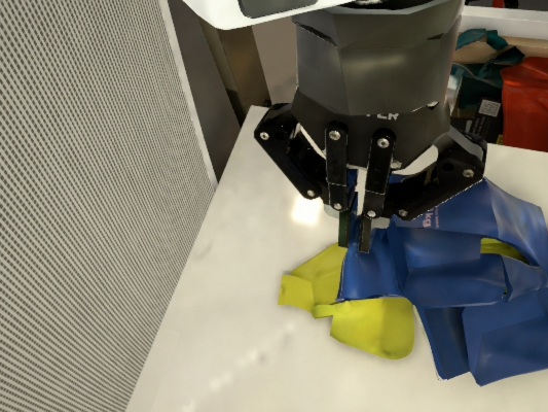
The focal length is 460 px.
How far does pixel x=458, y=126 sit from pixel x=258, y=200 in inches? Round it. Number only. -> 14
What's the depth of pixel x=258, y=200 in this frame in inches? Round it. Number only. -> 18
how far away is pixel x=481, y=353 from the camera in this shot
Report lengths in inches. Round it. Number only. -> 13
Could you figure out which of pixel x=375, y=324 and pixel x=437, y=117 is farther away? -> pixel x=375, y=324
